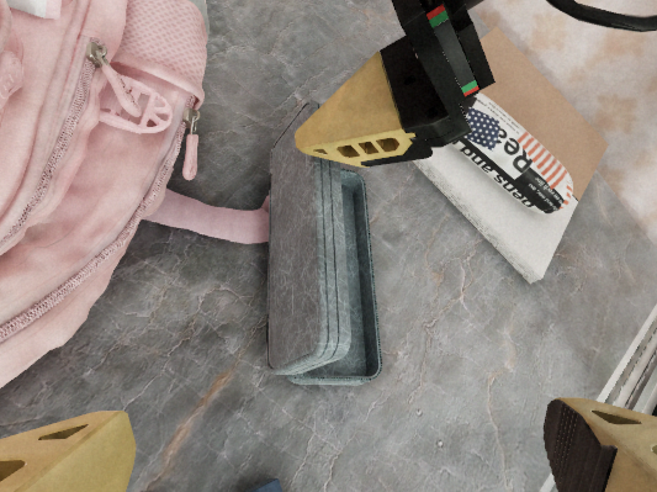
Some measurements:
### How far must the jaws travel forward to reach the level of the point at 428,451?
[A] 5.4 in
[B] 8.3 in
A

### How far must the jaws travel forward to reach the level of the blue grey pencil case at 326,295?
[A] 6.7 in
[B] 4.3 in
B

### How far must the jaws travel forward to reach the level of the point at 292,268?
[A] 11.2 in
[B] 2.7 in
[C] 1.3 in
[D] 5.5 in
D

### How far must the jaws travel forward to reach the level of the point at 297,11?
[A] 28.1 in
[B] 49.7 in
[C] 15.8 in
C

